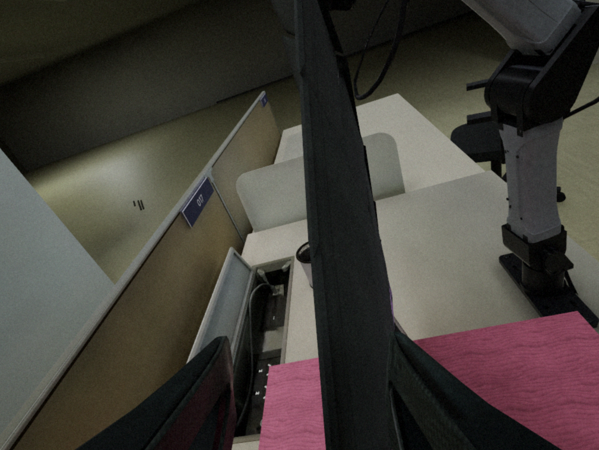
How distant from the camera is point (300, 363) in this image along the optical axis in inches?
21.28

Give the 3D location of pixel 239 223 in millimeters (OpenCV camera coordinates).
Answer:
(-225, -7, 1246)

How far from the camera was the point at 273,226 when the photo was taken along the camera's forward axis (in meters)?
1.179

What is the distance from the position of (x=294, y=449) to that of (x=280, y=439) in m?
0.025

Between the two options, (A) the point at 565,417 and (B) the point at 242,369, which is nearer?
(A) the point at 565,417

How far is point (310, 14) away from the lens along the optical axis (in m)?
0.171

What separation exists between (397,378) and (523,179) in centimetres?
51.1

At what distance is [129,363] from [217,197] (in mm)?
627

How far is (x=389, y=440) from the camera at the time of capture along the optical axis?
0.155 m

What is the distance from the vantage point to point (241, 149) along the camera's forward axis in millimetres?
1486

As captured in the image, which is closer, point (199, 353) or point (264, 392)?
point (199, 353)

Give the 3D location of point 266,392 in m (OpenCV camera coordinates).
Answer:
(-0.051, 0.260, 0.517)

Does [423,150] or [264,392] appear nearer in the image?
[264,392]

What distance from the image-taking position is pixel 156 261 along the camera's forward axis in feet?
2.384

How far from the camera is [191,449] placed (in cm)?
7.7

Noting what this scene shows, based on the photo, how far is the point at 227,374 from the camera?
0.085 m

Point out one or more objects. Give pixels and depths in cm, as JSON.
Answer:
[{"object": "folded dark garment", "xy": [357, 241], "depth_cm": 18.7}]

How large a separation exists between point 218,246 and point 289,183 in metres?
0.304
